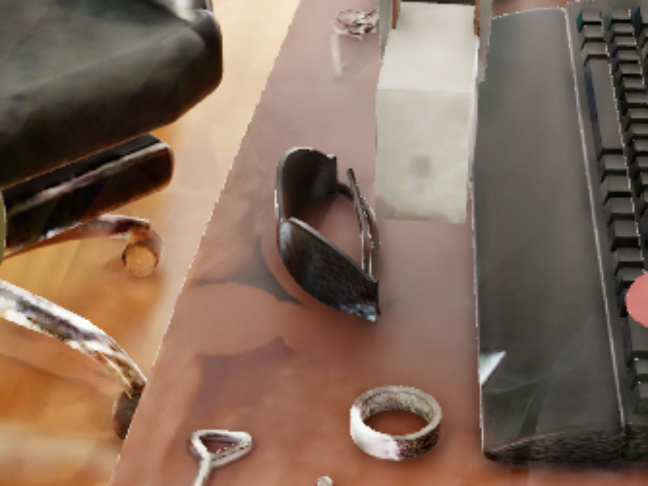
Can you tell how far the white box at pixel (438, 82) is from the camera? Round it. 99 centimetres.
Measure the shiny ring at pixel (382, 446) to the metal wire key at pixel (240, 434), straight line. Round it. 7 centimetres.
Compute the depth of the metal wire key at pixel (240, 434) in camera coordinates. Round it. 98 centimetres.
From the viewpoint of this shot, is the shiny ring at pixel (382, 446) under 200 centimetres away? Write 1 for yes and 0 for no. 1
